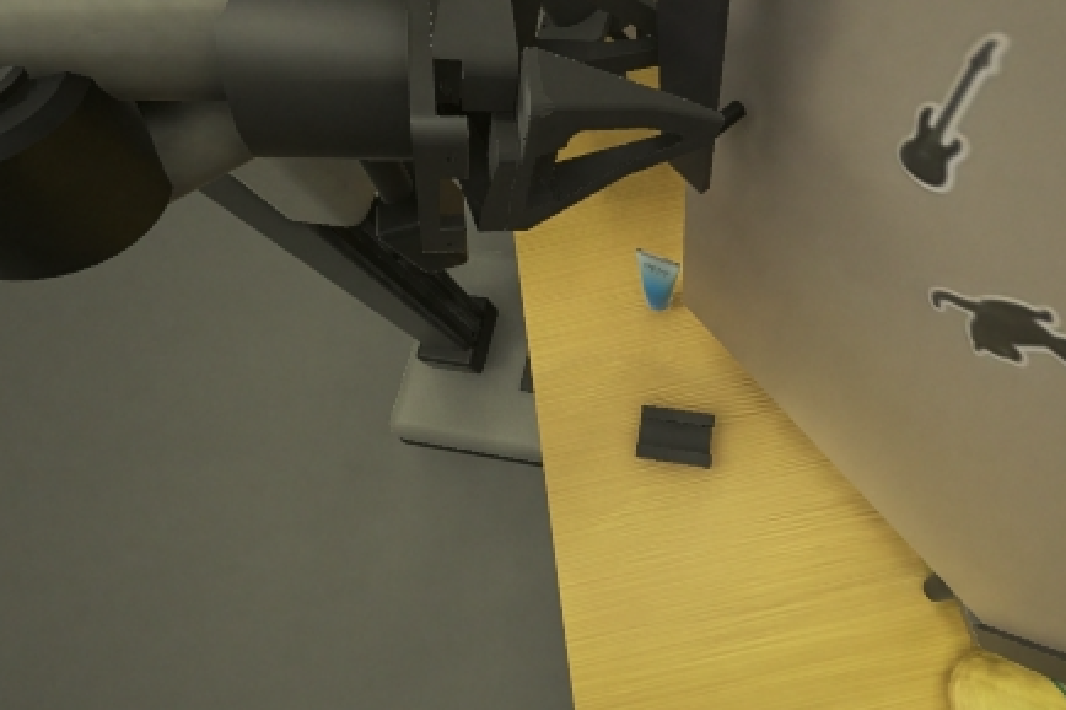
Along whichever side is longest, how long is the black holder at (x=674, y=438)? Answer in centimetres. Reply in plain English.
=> 8.1cm, roughly.
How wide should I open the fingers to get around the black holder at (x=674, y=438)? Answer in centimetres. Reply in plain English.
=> Probably around 5.7cm.
